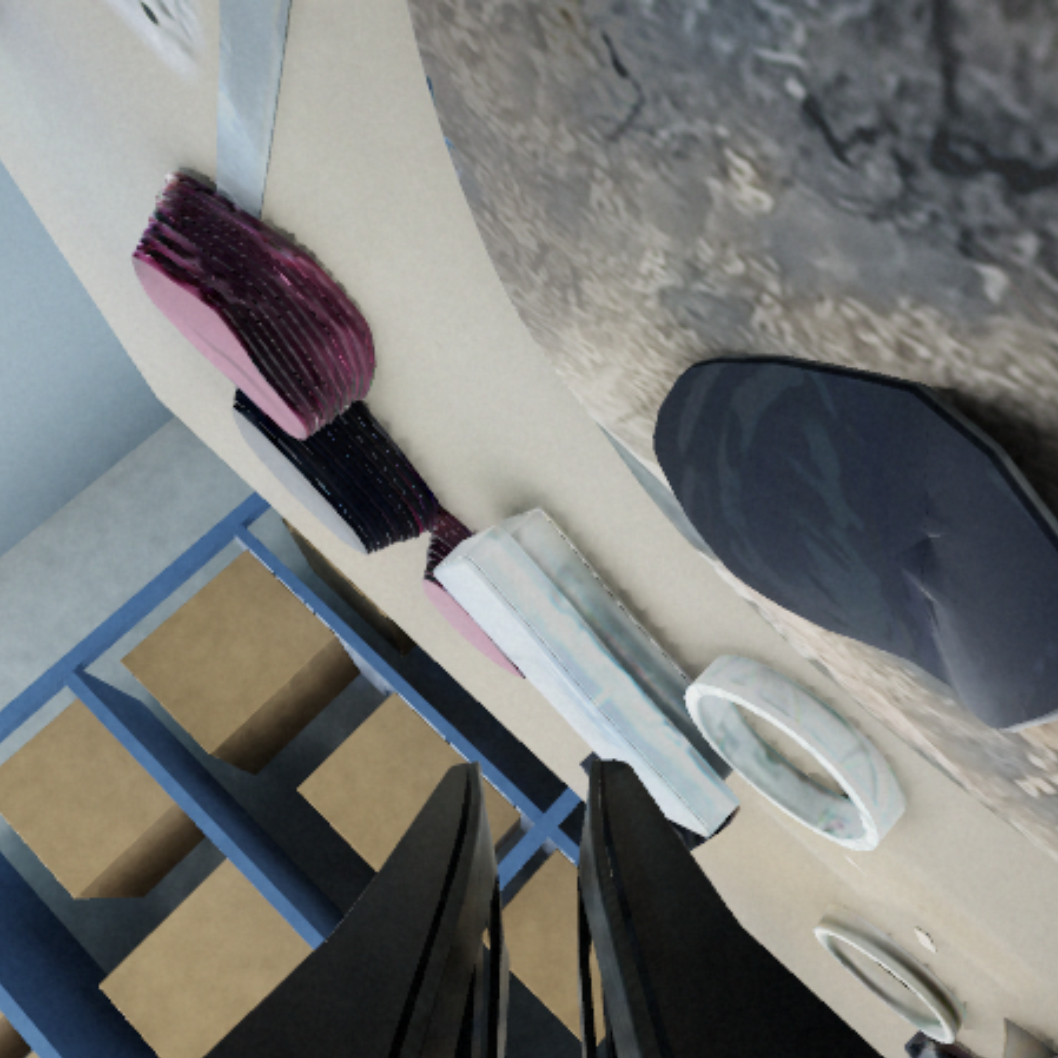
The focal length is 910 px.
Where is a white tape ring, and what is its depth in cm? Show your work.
Pixel: (778, 691)
Endpoints: (700, 674), (891, 826)
Apparent size = √((891 − 700)² + (826 − 674)²) = 244 px
Physical size ≈ 8.7 cm
Depth = focal length × physical size ÷ apparent size = 910 × 8.7 ÷ 244 = 32.4 cm
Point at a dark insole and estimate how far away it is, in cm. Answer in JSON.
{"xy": [840, 455], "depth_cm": 18.3}
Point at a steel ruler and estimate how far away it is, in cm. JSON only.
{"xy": [255, 57], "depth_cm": 27.7}
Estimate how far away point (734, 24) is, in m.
0.133
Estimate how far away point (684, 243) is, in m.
0.177
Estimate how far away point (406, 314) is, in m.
0.343
